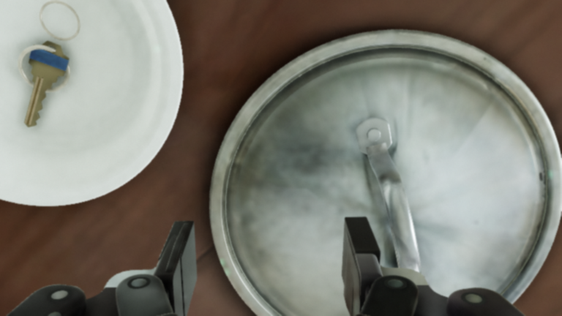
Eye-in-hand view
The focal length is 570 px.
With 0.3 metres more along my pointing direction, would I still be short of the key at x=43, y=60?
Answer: no
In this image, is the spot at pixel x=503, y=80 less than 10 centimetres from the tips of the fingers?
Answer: no
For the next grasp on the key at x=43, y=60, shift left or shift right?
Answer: left
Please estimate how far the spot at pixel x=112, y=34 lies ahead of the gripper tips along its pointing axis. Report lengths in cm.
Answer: 10.9
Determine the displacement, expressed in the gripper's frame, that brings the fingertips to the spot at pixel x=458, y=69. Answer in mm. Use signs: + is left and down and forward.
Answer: (-94, -43, +113)
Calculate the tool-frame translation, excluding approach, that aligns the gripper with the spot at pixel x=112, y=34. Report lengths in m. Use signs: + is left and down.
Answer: (+0.079, -0.061)
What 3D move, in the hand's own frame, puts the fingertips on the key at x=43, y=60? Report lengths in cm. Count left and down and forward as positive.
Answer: (+11.3, -4.9, +10.4)
